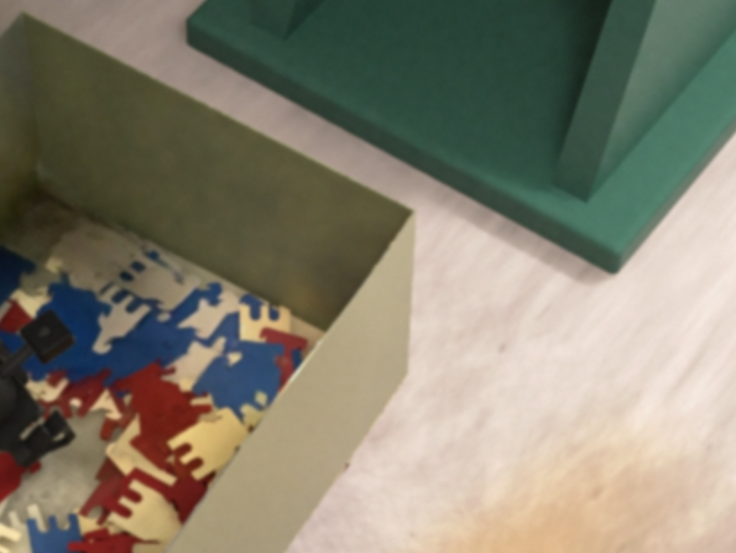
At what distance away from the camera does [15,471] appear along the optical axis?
3664mm

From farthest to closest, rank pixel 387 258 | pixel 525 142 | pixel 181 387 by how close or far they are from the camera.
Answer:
pixel 525 142
pixel 181 387
pixel 387 258

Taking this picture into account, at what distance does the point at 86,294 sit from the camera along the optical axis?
378.1cm

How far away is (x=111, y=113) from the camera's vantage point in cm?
367.1

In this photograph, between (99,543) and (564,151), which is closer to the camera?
(99,543)

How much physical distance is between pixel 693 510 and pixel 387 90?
0.661 meters

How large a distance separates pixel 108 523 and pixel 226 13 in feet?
2.489

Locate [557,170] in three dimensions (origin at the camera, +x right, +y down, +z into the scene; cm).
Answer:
(22.0, -12.3, 394.9)

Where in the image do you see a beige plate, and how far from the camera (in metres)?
(99, 255), 3.816 metres

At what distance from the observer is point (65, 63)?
3.647 m

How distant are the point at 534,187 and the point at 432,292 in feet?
0.576

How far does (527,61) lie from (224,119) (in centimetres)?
64.0

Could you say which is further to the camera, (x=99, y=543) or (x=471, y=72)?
(x=471, y=72)

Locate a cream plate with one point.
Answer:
(149, 523)

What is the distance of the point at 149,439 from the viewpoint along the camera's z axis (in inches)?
144.45

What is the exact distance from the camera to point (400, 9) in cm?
412.6

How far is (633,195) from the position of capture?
155.62 inches

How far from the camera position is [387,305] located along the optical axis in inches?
139.25

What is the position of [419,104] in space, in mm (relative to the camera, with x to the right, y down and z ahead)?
(61, -203, 4031)
